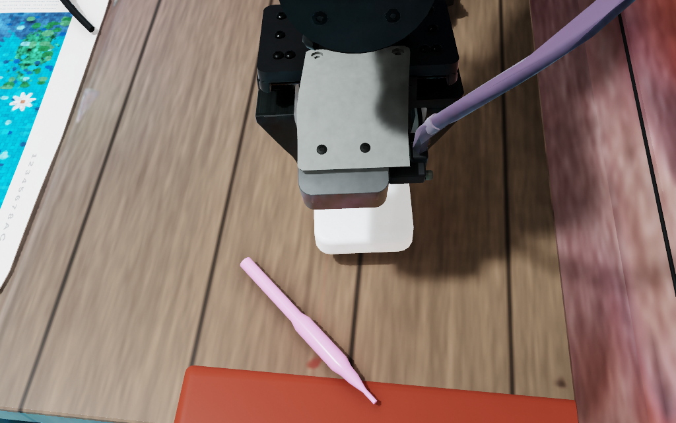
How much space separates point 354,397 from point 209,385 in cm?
8.3

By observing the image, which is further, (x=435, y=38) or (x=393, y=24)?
(x=435, y=38)

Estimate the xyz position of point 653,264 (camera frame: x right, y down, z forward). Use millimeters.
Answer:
(181, 30, 390)

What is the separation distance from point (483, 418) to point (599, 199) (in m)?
0.16

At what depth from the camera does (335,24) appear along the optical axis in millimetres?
246

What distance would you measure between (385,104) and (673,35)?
24.3 cm

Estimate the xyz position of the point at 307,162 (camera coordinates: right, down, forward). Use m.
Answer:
(-0.014, -0.022, 0.312)

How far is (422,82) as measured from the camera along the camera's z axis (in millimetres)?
361

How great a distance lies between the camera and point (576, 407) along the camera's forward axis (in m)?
0.37

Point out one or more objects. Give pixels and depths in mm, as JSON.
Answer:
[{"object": "pink pen", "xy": [321, 344], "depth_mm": 386}, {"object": "black cable", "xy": [73, 8], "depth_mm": 533}]

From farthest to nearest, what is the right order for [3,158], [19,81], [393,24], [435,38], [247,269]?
[19,81] > [3,158] > [247,269] > [435,38] > [393,24]

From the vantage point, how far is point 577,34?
197 millimetres

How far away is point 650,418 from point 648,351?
35 millimetres

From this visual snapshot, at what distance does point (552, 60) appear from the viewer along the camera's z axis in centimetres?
20.6

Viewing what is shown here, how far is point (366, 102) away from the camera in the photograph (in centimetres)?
32.0

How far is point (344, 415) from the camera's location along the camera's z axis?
0.38m

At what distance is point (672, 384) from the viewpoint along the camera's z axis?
356 millimetres

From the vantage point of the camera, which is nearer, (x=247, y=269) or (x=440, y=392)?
(x=440, y=392)
